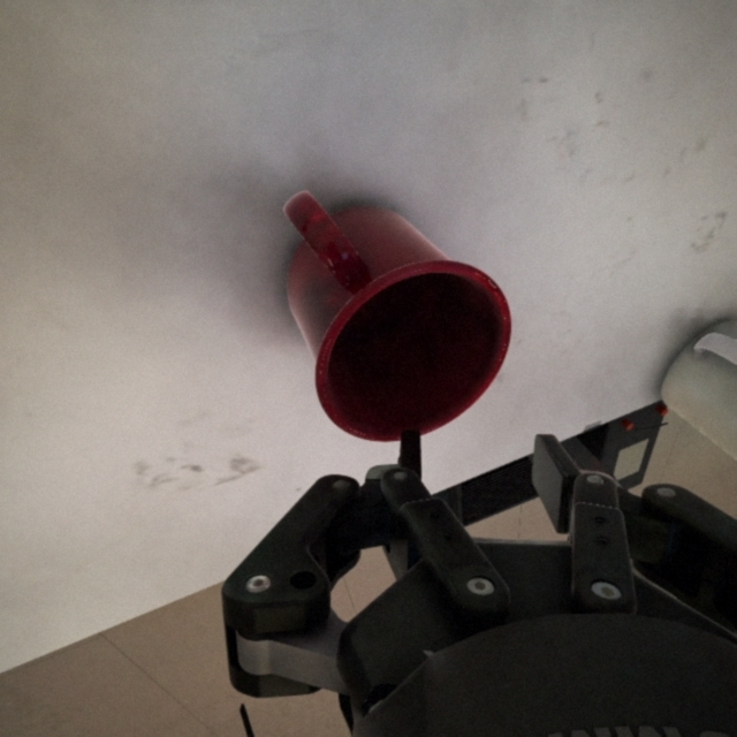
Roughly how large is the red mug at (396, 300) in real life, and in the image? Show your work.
Physical span ~ 12.3 cm
Opposite edges: (367, 206), (437, 429)
Span in pixels = sqrt((437 - 367)**2 + (429 - 206)**2) = 234 px
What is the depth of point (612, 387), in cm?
46.1
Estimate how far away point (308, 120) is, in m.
0.243
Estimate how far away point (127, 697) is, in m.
1.443
